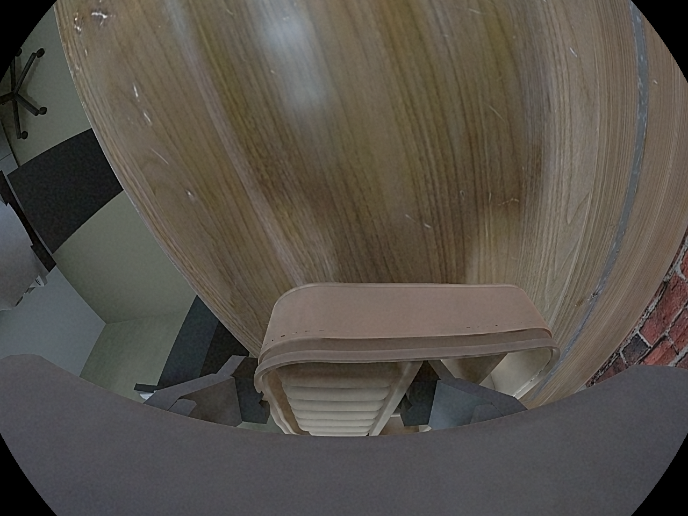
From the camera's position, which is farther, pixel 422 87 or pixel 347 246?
pixel 347 246

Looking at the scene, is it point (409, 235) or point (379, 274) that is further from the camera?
point (379, 274)

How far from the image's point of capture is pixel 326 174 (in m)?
0.166

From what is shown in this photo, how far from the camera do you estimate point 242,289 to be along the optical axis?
0.232 metres

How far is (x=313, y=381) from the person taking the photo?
69 millimetres

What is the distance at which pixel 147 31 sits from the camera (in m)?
0.092

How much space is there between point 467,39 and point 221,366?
66.2 cm

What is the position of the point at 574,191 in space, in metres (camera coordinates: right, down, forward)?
(0.198, -0.057, 0.163)

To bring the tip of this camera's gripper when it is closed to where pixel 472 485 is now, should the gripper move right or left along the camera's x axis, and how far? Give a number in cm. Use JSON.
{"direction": "right", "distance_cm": 2.0}

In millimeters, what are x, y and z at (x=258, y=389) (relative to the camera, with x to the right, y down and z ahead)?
(-25, 39, 68)

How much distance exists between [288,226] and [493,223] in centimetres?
15.9

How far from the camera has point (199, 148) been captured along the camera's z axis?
0.150 metres

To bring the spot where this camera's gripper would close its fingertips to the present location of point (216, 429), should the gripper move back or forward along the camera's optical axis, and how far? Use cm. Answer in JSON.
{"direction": "back", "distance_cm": 5.4}

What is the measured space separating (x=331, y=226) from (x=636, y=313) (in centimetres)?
63.6

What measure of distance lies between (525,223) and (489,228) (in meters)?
0.037

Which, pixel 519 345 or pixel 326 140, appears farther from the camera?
pixel 326 140

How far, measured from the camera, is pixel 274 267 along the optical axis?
215mm

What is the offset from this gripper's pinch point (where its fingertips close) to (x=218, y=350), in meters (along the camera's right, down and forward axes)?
(-0.283, 0.167, 0.445)

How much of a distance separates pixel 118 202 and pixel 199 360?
123.1 centimetres

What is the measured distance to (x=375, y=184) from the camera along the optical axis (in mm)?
170

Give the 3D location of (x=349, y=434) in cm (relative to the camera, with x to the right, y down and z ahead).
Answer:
(0.3, 8.8, 11.2)

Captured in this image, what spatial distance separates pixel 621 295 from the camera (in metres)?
0.256

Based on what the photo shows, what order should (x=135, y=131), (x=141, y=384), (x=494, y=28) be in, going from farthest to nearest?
(x=141, y=384)
(x=135, y=131)
(x=494, y=28)

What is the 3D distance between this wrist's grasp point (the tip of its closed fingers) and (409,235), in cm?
13.2

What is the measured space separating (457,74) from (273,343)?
16.7 centimetres

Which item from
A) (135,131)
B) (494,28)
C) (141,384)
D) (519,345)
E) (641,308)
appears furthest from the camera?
(141,384)

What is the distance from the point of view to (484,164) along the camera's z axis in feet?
0.517
